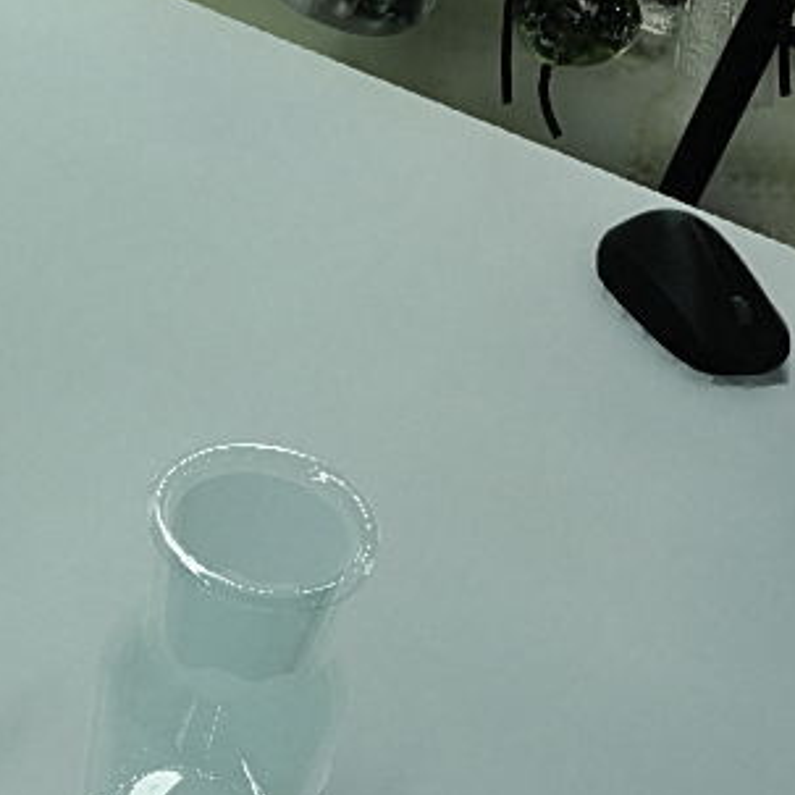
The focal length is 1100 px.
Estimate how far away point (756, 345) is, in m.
0.425
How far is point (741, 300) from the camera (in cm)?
42.8
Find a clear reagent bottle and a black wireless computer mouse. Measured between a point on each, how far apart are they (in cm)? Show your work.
Clear reagent bottle: pixel (203, 693), depth ≈ 16.8 cm
Black wireless computer mouse: pixel (686, 271), depth ≈ 42.9 cm
Gap in the image plane ≈ 19.2 cm
Depth gap = 42.9 − 16.8 = 26.1 cm
Distance = √(gap in the image plane² + depth gap²) = √(19.2² + 26.1²) = 32.4 cm
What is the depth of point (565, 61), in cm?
63.9
